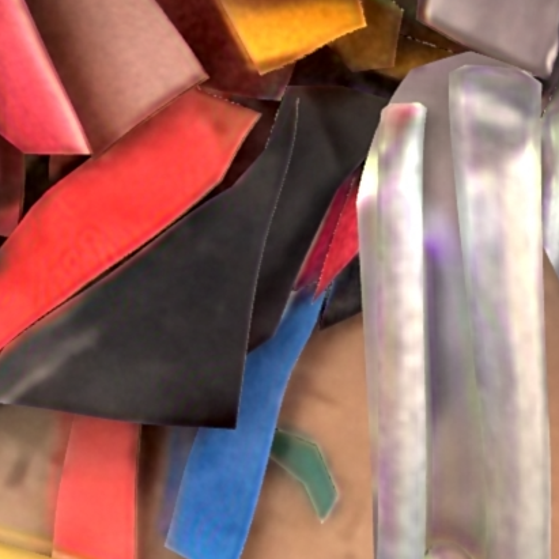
[INFO] depth to the spot at (167, 279) (mm): 174
[INFO] depth at the silver utility knife located at (465, 274) (mm): 103
[INFO] est. distance the black offcut located at (128, 337) to the silver utility knife located at (465, 274) (mm): 94
[INFO] depth at the black offcut located at (128, 337) (mm): 178
[INFO] nearer of the spot at (219, 238) and the spot at (444, 434): spot at (444, 434)
[INFO] the spot at (516, 259)/the spot at (272, 188) closer to camera: spot at (516, 259)
[INFO] the spot at (358, 37) range from camera (mm): 166
[INFO] depth to the spot at (331, 342) (mm): 190
